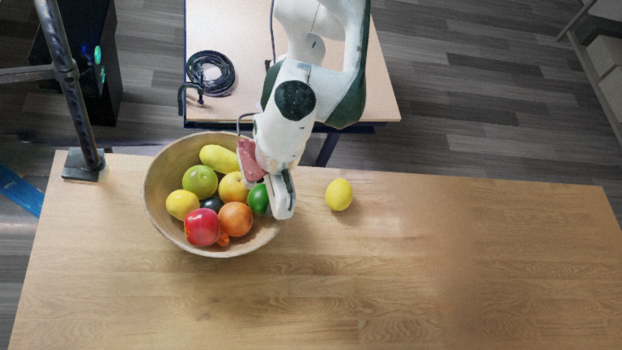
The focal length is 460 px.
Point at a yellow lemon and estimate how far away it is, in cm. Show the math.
Position in the image: (338, 198)
Opposite edges: (338, 178), (338, 210)
Apparent size = 210 − 178 = 32 px
Actual size ≈ 8.2 cm
Depth = focal length × actual size ÷ apparent size = 460 × 8.2 ÷ 32 = 117.9 cm
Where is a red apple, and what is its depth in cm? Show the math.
Position in the image: (199, 230)
Opposite edges: (199, 208), (204, 246)
Apparent size = √((204 − 199)² + (246 − 208)²) = 38 px
Actual size ≈ 7.9 cm
Depth = focal length × actual size ÷ apparent size = 460 × 7.9 ÷ 38 = 95.6 cm
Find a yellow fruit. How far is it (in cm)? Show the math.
Position in the image: (175, 206)
Opposite edges: (171, 214), (192, 193)
Apparent size = √((192 − 171)² + (214 − 193)²) = 30 px
Actual size ≈ 6.2 cm
Depth = focal length × actual size ÷ apparent size = 460 × 6.2 ÷ 30 = 95.1 cm
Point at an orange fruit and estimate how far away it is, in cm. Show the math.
Position in the image: (229, 215)
Opposite edges: (235, 201), (235, 236)
Apparent size = 236 − 201 = 35 px
Actual size ≈ 7.4 cm
Depth = focal length × actual size ÷ apparent size = 460 × 7.4 ÷ 35 = 97.3 cm
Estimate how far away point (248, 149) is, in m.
0.870
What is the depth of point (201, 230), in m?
0.923
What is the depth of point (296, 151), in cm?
80.7
